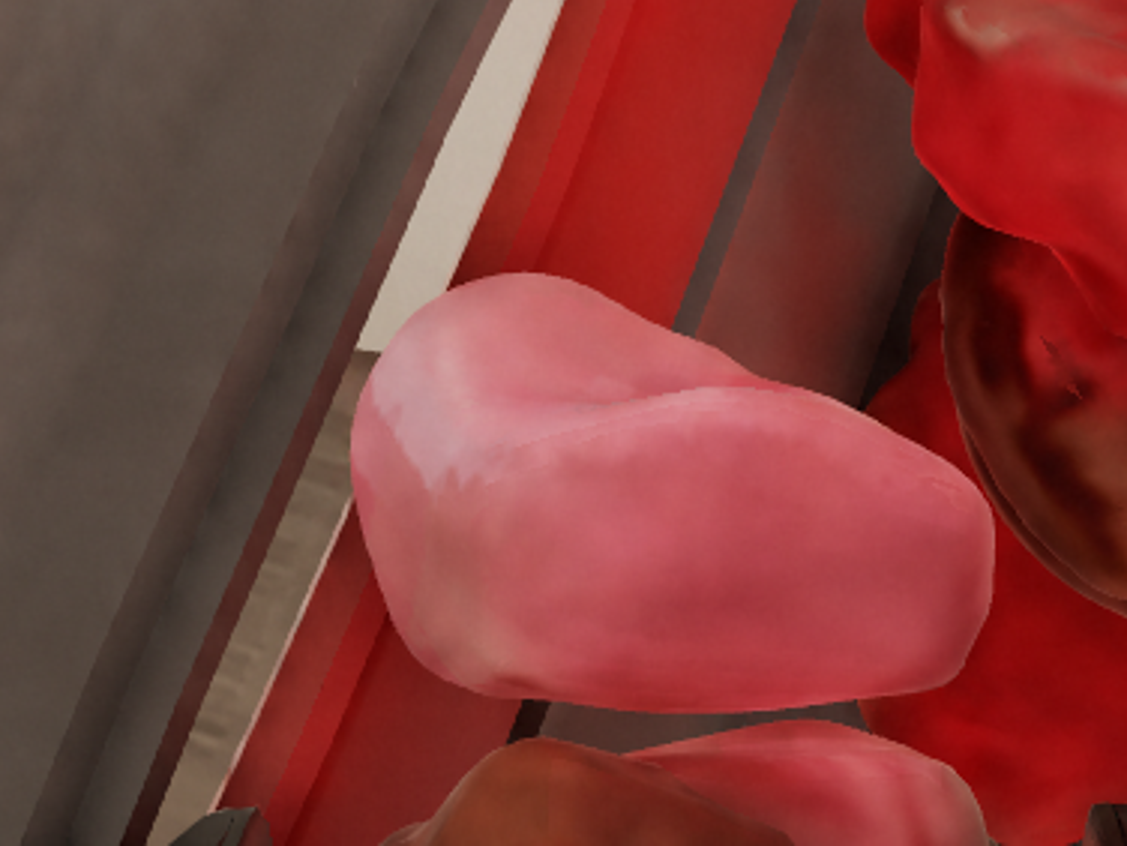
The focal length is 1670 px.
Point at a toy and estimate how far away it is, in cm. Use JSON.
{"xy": [636, 559], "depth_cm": 7.7}
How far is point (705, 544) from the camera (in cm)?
7.6
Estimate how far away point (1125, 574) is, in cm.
12.2
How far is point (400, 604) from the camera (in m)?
0.09
